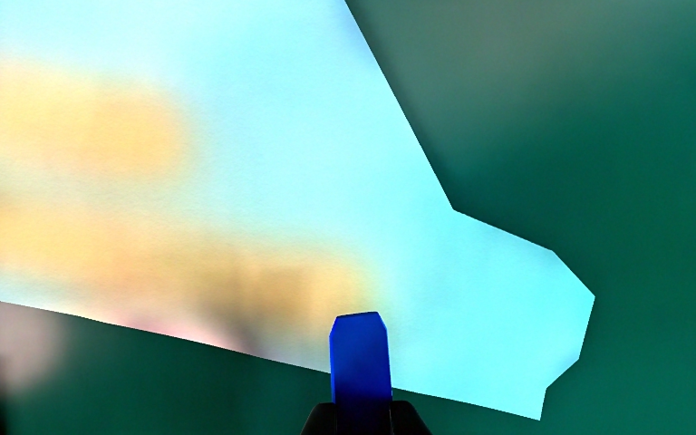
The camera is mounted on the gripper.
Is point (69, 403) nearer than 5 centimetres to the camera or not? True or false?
False.
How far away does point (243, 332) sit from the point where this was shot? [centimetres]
12.5 centimetres.
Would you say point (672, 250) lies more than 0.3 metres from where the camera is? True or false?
False.
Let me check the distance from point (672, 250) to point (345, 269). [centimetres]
5.8 centimetres.
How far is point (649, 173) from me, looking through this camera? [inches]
4.8 inches.
